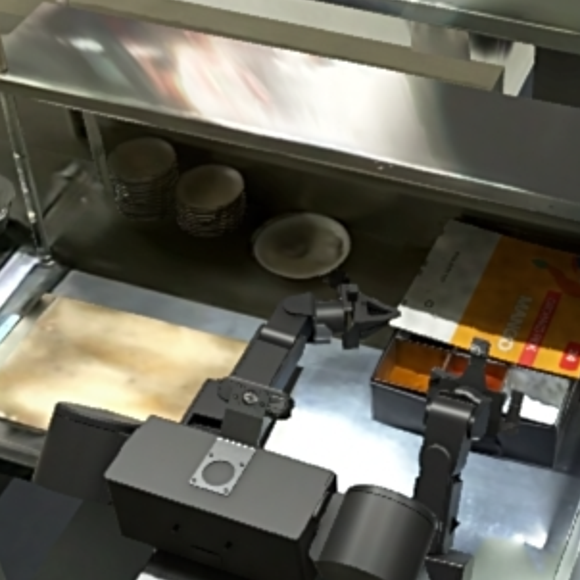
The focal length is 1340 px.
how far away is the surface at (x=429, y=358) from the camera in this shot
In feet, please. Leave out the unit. 7.4
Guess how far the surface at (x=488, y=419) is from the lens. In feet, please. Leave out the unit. 6.4
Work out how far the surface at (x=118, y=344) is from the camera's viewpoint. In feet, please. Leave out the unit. 7.9
